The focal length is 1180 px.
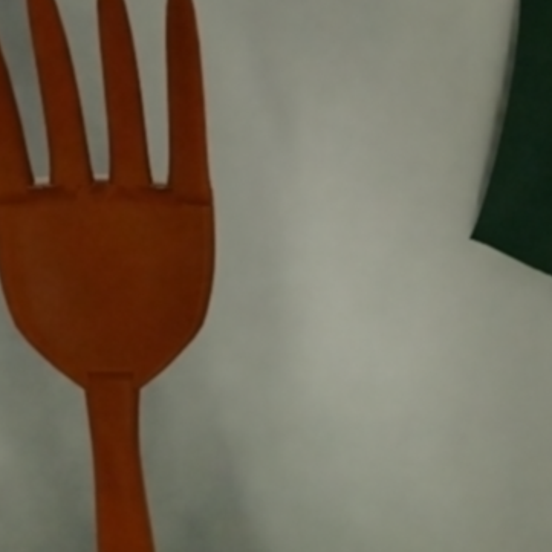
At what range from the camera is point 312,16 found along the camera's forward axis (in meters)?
0.199

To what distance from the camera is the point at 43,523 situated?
244 millimetres

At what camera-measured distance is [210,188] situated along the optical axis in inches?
5.43

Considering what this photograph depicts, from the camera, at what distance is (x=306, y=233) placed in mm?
217

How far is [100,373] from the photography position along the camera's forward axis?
149 mm

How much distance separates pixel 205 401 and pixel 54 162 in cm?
10.4

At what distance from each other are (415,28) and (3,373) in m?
0.102

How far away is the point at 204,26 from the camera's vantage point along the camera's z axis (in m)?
0.199

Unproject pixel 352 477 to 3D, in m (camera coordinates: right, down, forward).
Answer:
(0.016, 0.041, 0.241)

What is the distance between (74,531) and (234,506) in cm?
3.4

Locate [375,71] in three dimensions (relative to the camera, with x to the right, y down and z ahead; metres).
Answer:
(0.017, -0.035, 0.204)

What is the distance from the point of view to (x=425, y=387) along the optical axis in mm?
232

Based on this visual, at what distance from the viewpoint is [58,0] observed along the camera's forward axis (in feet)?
0.644

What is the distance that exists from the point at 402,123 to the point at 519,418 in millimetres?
67
